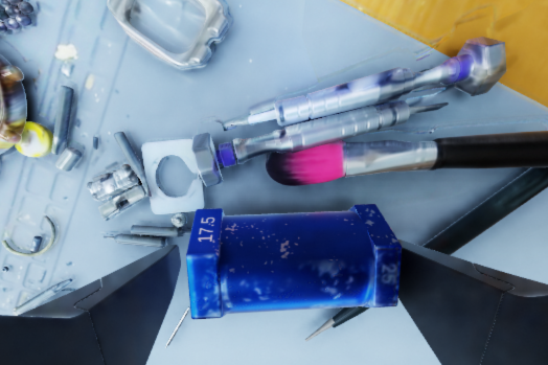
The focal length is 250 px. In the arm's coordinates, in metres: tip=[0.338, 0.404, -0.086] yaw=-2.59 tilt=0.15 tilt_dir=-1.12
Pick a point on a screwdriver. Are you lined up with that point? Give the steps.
Screwdriver: pixel (473, 75)
Where the gripper would land: (277, 244)
Gap right in the picture ≈ 0.078 m
Gap up in the picture ≈ 0.070 m
Picture right, in the arm's axes = (cos(yaw), sin(yaw)) = (cos(-2.59), sin(-2.59)) = (-0.852, -0.524)
Picture up, in the arm's axes = (-sin(yaw), cos(yaw)) = (0.524, -0.852)
Move = gap right · picture right + gap up · picture up = 0.078 · (-0.852, -0.524) + 0.070 · (0.524, -0.852) = (-0.030, -0.101) m
Goal = tip + move = (0.338, 0.404) + (-0.030, -0.101) = (0.308, 0.303) m
Distance to move = √((-0.030)² + (-0.101)²) = 0.105 m
Lined up (within 0.02 m)? 0.105 ≥ 0.02, so no
